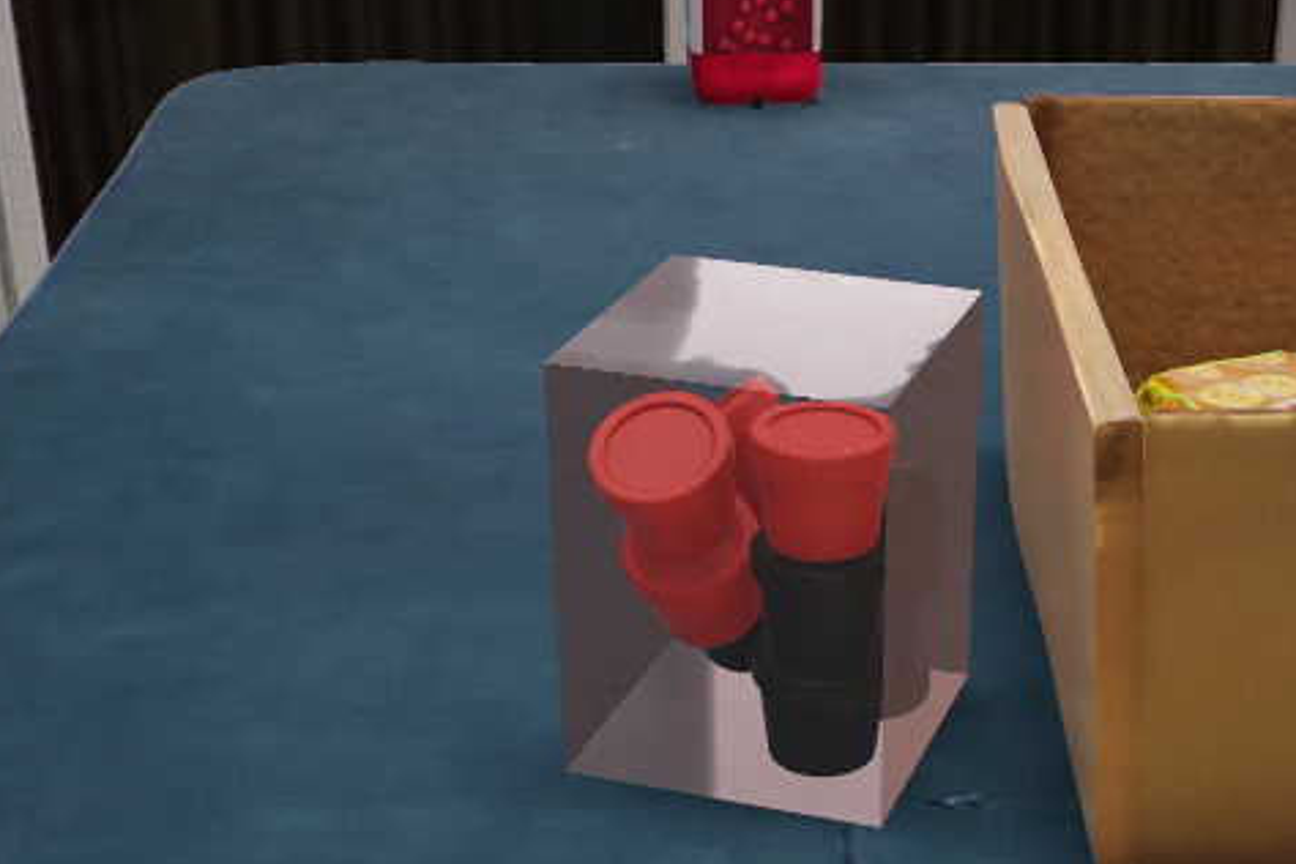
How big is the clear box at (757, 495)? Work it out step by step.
True size ≈ 13.0 cm
Edge pixels: (746, 803), (766, 265)
Size in the image = √((766 - 746)² + (803 - 265)²) = 538 px
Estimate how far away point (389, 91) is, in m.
1.126
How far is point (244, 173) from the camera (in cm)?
100.7
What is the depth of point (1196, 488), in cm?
50.0
